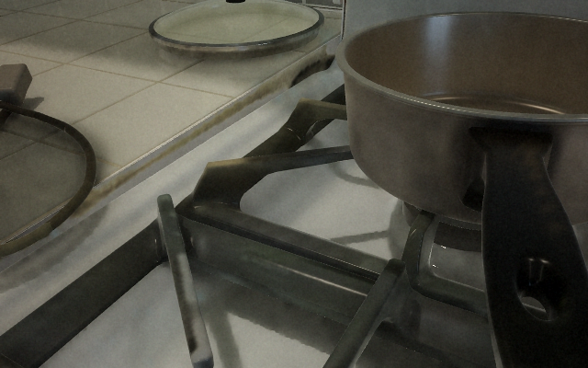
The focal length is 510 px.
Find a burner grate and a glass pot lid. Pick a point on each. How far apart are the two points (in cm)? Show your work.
Burner grate: pixel (437, 331), depth: about 19.9 cm
Glass pot lid: pixel (214, 28), depth: about 45.3 cm
Gap across the image: about 23.1 cm
Depth gap = 45.3 - 19.9 = 25.4 cm
Distance = sqrt(gap across the image^2 + depth gap^2) = sqrt(23.1^2 + 25.4^2) = 34.3 cm
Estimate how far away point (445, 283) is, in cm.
21.8
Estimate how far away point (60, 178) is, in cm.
29.1
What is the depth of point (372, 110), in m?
0.22
